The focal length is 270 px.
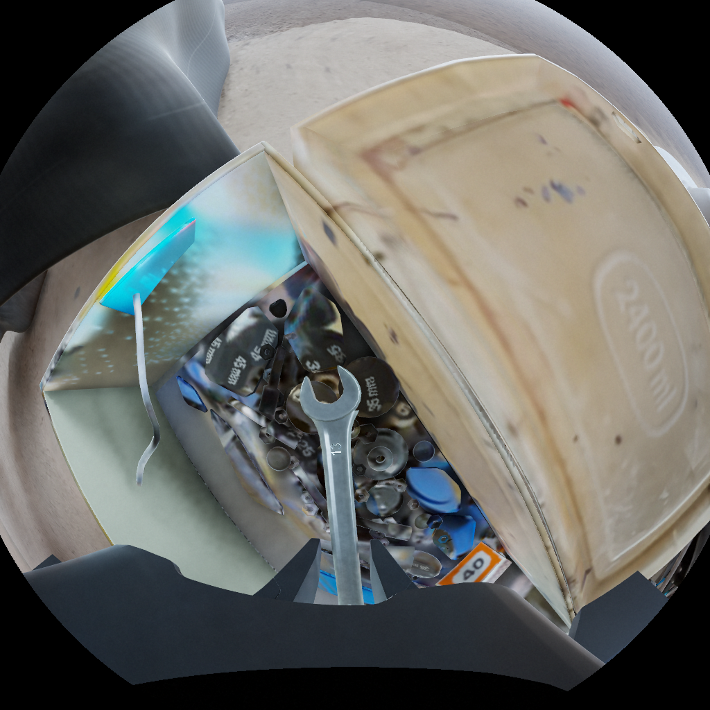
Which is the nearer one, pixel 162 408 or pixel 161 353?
pixel 161 353

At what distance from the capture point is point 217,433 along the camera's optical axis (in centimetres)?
17.1

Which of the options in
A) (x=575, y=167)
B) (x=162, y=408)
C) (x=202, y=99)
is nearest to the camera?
(x=575, y=167)

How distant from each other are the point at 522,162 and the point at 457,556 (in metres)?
0.255

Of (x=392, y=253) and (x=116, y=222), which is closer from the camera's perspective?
(x=392, y=253)

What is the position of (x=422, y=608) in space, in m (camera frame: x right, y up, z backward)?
(0.005, -0.018, -0.013)

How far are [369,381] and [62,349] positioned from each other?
0.172 m

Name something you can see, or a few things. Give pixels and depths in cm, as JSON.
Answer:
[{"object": "silver open end wrench", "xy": [337, 446], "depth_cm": 11.2}, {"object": "flat pointed strip", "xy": [224, 431], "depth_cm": 16.8}]

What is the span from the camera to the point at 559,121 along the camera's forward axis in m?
0.078

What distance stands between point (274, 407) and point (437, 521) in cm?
13.7

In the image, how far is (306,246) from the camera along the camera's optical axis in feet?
0.471

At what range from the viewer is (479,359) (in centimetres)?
8.4

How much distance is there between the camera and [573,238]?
0.086 metres

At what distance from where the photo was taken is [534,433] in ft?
0.297

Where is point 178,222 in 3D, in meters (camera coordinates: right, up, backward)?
(-0.068, 0.051, -0.082)

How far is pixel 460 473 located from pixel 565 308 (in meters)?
0.124

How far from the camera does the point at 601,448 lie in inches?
3.52

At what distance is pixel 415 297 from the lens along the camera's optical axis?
8.2 centimetres
